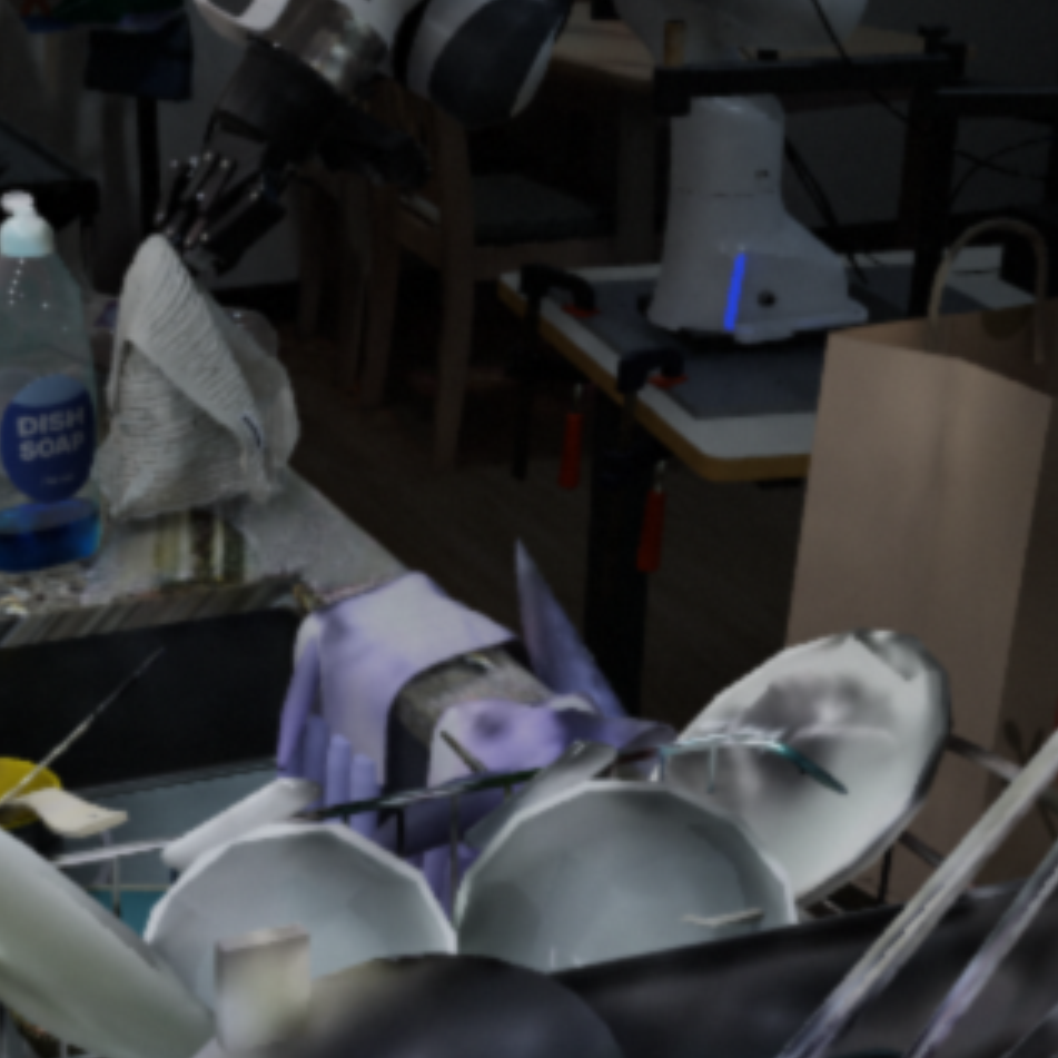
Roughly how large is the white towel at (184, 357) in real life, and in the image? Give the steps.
Real span ≈ 18.7 cm
Edge pixels: (169, 244), (205, 503)
Apparent span = √((205 − 169)² + (503 − 244)²) = 261 px
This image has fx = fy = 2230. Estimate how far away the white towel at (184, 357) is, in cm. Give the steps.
Distance from the camera = focal length × real span / apparent span = 2230 × 18.7 / 261 = 159.8 cm
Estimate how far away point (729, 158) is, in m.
2.197
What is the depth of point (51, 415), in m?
1.447
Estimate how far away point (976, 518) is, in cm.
138.3
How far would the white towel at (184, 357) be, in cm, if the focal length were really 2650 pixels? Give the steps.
Distance from the camera = focal length × real span / apparent span = 2650 × 18.7 / 261 = 189.9 cm
